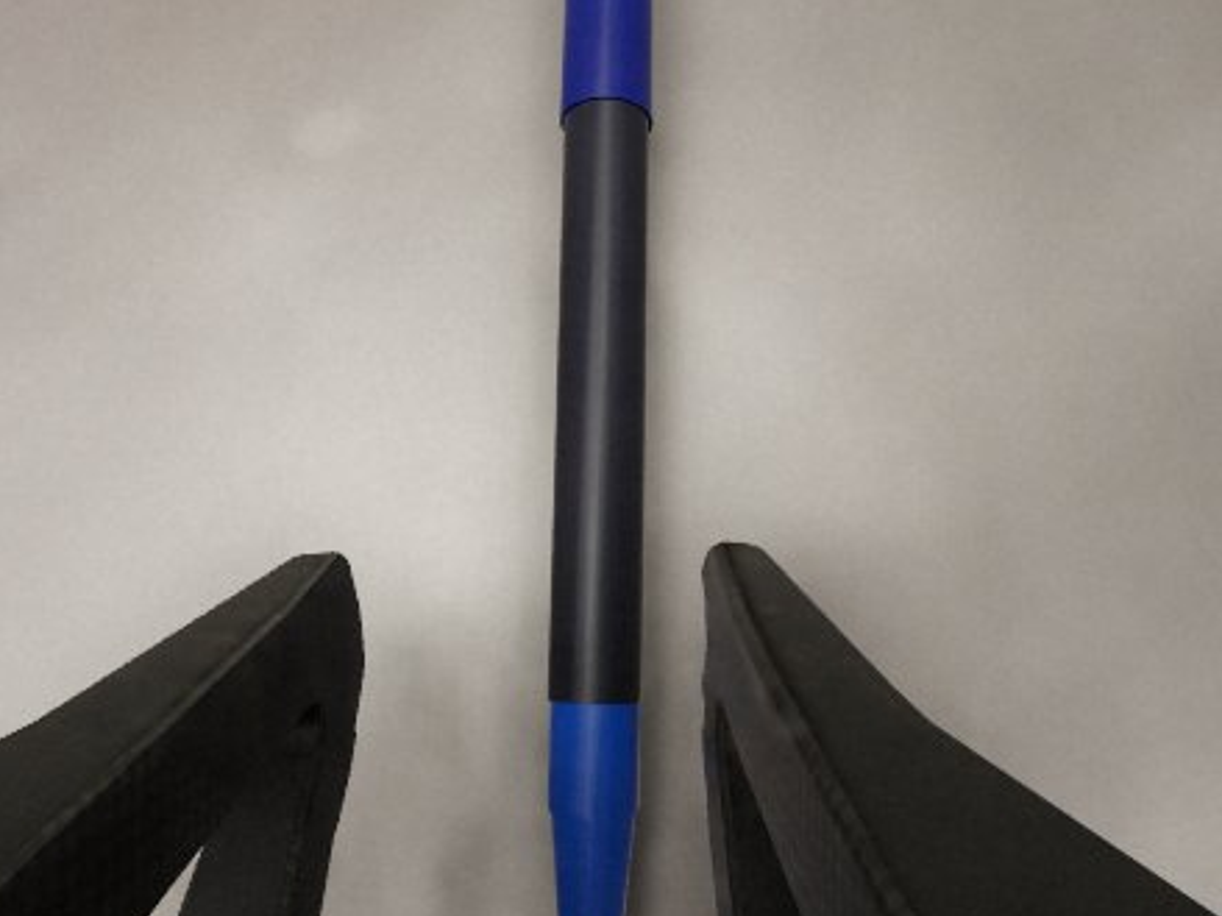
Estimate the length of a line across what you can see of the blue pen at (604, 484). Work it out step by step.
Actual span ≈ 1.0 cm
Edges: (554, 483), (645, 485)
Span in pixels = √((645 - 554)² + (485 - 483)²) = 91 px
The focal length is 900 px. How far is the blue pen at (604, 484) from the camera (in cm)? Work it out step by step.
Distance = focal length × actual span / span in pixels = 900 × 1.0 / 91 = 9.9 cm
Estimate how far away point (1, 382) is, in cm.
11.5
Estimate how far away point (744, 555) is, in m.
0.08
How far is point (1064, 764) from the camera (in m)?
0.10
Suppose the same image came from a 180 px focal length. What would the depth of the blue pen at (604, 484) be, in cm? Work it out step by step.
Distance = focal length × actual span / span in pixels = 180 × 1.0 / 91 = 2.0 cm
